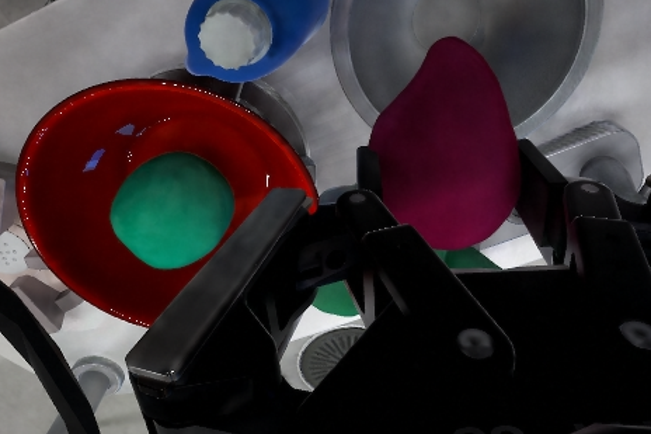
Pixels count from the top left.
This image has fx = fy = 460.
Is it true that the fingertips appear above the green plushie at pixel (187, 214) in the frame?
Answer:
yes
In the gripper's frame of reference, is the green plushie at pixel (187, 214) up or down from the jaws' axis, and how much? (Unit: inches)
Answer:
2.1 in down
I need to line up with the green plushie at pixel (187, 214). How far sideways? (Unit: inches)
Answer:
4.7 in left
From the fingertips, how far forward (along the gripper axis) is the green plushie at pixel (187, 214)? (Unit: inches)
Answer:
about 2.1 in
